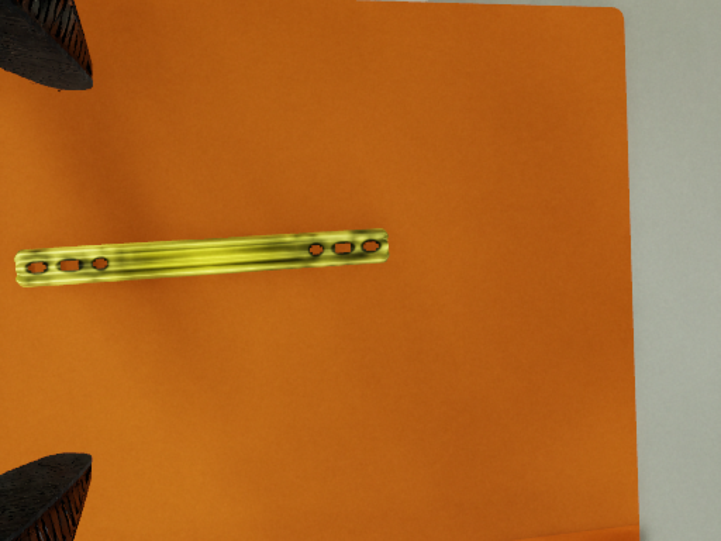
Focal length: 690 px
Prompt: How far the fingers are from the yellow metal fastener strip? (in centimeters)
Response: Approximately 6.5 centimetres.

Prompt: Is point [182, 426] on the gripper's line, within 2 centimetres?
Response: No.

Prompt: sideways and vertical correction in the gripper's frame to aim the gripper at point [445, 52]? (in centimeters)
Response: Right by 9.7 centimetres / up by 8.7 centimetres.

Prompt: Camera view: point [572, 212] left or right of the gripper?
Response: Right.

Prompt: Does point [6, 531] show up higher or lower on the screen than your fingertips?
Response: Lower.

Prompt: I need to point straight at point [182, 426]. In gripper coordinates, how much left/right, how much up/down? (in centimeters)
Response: Left by 0.2 centimetres / down by 5.8 centimetres.

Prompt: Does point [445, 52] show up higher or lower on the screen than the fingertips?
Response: Higher.

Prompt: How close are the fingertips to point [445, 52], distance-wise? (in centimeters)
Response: Approximately 15.8 centimetres.

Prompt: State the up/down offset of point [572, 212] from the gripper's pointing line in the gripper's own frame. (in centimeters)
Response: Up by 2.5 centimetres.

